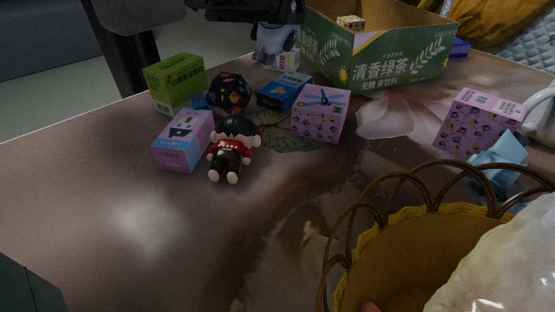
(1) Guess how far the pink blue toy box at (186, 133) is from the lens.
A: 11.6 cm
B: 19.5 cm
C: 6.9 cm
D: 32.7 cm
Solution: D
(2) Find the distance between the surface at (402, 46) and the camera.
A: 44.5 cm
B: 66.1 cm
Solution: A
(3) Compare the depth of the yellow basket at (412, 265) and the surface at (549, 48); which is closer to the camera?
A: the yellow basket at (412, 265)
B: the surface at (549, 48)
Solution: A
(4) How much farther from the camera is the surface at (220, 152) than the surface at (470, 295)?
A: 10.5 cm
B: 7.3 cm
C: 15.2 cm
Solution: C
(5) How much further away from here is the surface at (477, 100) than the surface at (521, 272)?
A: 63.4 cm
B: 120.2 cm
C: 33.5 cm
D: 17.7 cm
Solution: D
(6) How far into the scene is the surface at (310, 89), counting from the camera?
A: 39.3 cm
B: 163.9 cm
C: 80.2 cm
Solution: A
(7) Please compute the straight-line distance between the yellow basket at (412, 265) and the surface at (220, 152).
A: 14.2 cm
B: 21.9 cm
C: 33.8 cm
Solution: B
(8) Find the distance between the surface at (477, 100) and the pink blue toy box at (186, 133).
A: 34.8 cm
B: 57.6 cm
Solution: A
